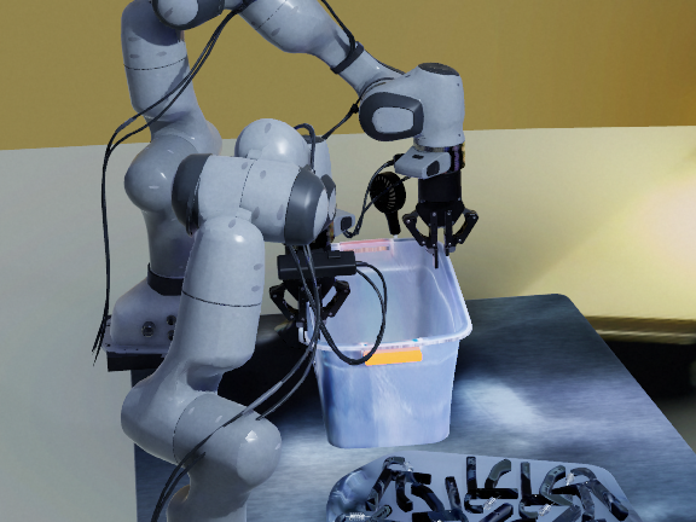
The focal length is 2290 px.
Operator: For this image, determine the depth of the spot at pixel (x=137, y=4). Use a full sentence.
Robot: The spot at pixel (x=137, y=4) has a depth from the camera of 3.87 meters.
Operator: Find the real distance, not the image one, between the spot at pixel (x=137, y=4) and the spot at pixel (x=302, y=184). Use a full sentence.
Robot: distance from the spot at pixel (x=137, y=4) to the spot at pixel (x=302, y=184) is roughly 0.87 meters
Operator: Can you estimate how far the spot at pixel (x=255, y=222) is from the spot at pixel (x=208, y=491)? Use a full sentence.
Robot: In the real scene, the spot at pixel (x=208, y=491) and the spot at pixel (x=255, y=222) are separated by 0.37 meters, point to point.
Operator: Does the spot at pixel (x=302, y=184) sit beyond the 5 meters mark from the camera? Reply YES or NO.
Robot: NO.
